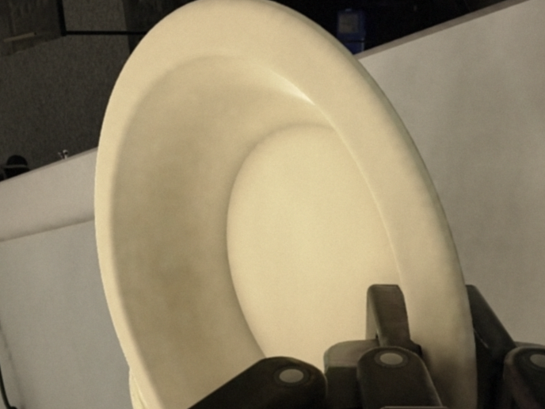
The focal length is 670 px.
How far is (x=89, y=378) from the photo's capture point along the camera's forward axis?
52.1cm

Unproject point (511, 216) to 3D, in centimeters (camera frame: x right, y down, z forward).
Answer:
(8.3, 0.4, 23.2)

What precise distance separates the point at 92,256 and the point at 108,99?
1.59 m

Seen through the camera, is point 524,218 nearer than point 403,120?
Yes

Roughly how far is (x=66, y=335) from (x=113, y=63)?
4.947ft

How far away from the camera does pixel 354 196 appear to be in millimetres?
188

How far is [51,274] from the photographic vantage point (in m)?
0.54

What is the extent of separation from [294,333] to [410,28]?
91.4 cm

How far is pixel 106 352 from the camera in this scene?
1.604ft

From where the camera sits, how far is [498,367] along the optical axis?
0.418 ft

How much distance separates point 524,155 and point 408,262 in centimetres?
11.6

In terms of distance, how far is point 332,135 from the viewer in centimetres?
19.1

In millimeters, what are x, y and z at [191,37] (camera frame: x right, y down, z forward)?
(-21, -43, 175)

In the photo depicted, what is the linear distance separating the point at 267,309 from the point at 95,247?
0.902 feet

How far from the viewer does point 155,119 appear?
0.684ft

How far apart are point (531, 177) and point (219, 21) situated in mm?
122

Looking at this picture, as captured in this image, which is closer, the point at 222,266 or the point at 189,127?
the point at 189,127

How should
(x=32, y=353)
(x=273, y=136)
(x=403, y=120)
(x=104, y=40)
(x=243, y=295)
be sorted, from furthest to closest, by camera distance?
1. (x=104, y=40)
2. (x=32, y=353)
3. (x=403, y=120)
4. (x=243, y=295)
5. (x=273, y=136)

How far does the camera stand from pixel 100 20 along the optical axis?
194.8 centimetres

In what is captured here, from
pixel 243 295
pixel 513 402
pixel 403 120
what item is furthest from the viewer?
pixel 403 120

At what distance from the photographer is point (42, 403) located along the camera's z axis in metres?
0.61

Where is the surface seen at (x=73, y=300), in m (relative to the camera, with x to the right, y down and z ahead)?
(-0.154, 0.074, 0.519)

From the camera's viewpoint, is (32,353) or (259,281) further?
(32,353)
